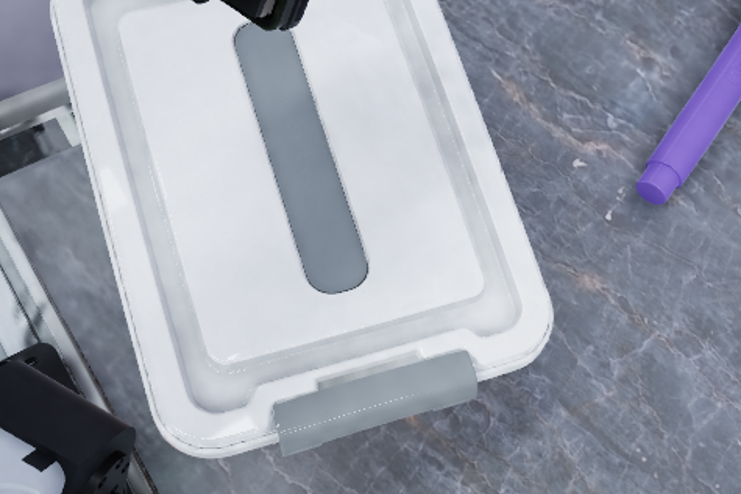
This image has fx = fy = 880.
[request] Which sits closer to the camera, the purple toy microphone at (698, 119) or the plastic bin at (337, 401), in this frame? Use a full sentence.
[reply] Comparing how far the purple toy microphone at (698, 119) and the plastic bin at (337, 401) are from the camera, the nearer is the plastic bin.
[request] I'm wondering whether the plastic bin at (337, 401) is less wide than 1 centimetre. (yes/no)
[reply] no
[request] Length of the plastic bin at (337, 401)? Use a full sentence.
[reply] At full length, the plastic bin at (337, 401) measures close to 10.5 centimetres.
